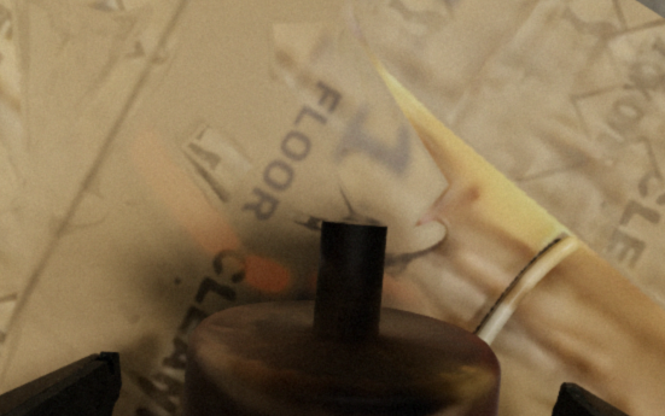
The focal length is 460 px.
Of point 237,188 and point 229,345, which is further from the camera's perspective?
point 237,188

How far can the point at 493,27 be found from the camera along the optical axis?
12.6 centimetres

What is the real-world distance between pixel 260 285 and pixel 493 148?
7.6 centimetres

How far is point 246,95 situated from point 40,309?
83 millimetres

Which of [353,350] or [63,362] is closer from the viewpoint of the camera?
[353,350]

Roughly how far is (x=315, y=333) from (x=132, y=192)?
2.76 inches

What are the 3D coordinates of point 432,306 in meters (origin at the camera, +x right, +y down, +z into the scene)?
(0.028, 0.028, 0.128)

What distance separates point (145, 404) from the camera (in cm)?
13.1

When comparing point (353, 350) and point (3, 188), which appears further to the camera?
point (3, 188)

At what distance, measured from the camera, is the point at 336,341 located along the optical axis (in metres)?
0.090

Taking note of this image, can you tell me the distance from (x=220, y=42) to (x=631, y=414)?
155 millimetres

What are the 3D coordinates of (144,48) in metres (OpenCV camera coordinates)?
(-0.053, -0.045, 0.129)

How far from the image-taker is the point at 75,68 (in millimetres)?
130

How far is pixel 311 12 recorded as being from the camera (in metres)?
0.127

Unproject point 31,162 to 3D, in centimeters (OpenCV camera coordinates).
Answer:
(-8.4, -1.3, 13.1)

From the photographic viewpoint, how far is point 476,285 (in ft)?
0.418

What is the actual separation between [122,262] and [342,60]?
8.3cm

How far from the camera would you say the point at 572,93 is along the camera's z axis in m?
0.125

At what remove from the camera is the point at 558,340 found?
12.7 centimetres

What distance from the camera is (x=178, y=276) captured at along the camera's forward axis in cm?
13.0

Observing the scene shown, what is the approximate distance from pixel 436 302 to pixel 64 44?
127 mm
